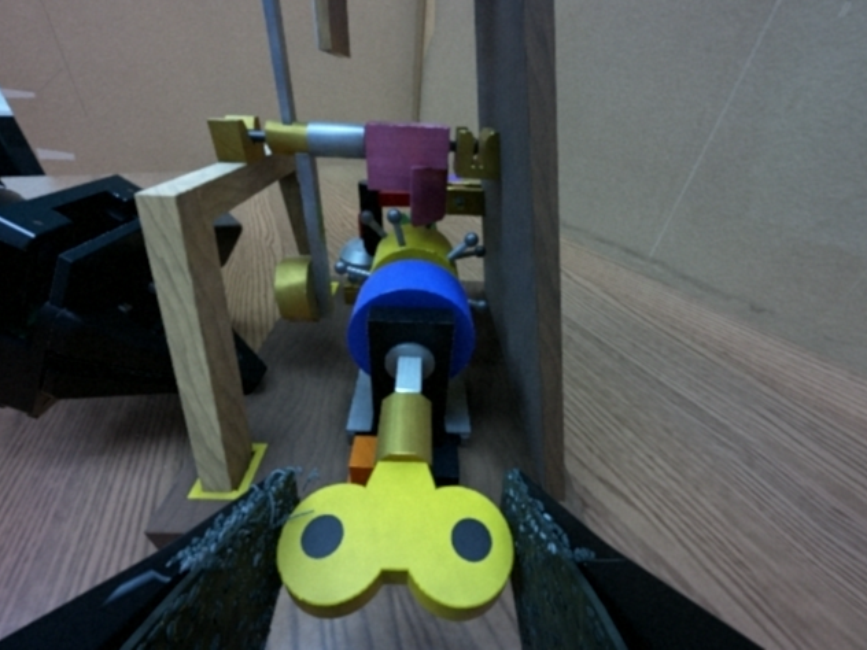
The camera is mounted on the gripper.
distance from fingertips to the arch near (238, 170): 13.4 cm.
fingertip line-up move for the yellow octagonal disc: 5.9 cm left, then 3.0 cm up.
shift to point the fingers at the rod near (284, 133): 5.0 cm left, then 9.7 cm up.
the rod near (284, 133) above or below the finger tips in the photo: Above.
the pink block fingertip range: 12.6 cm.
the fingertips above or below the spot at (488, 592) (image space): Above.
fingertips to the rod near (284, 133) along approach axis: 9.1 cm.
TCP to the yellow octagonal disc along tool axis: 10.0 cm.
